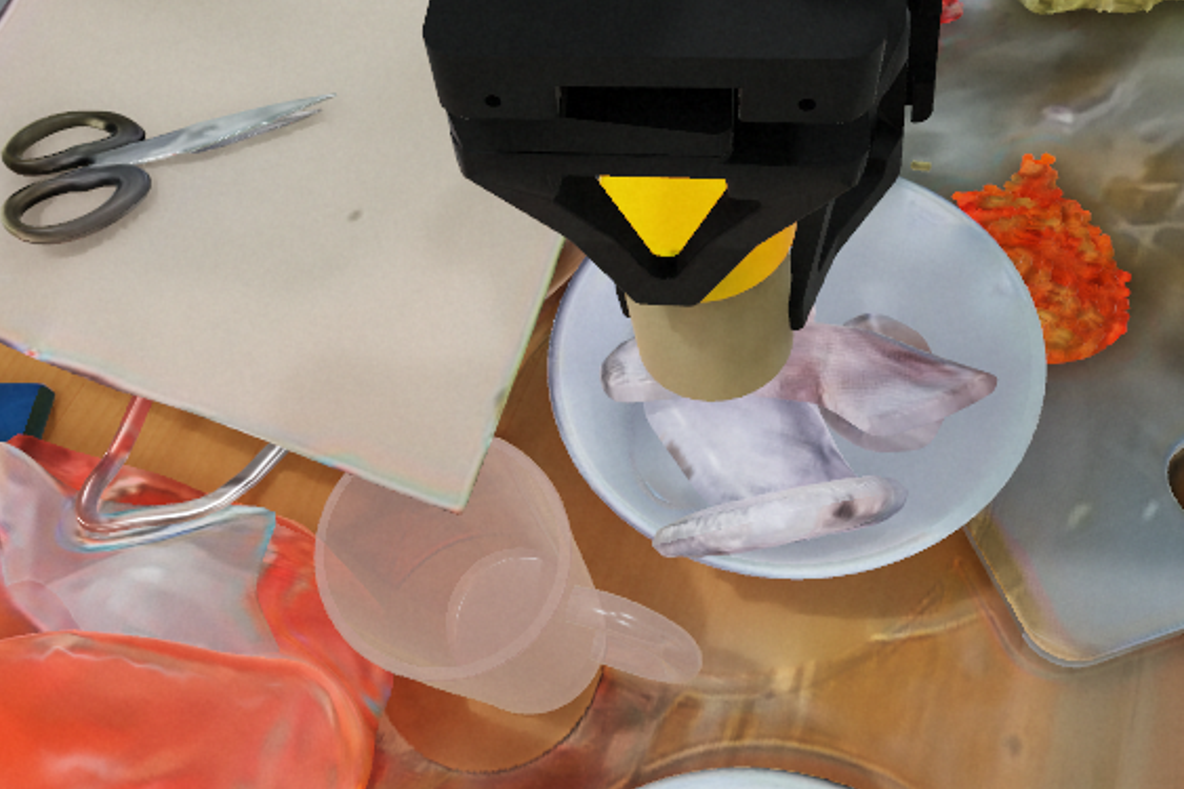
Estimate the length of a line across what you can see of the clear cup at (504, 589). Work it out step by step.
Physical size ≈ 6.1 cm
Opposite edges: (407, 677), (570, 530)
Apparent size = sqrt((570 - 407)^2 + (677 - 530)^2) = 219 px
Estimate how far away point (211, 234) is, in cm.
41.0
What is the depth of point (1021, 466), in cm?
40.2
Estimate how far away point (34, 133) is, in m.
0.444
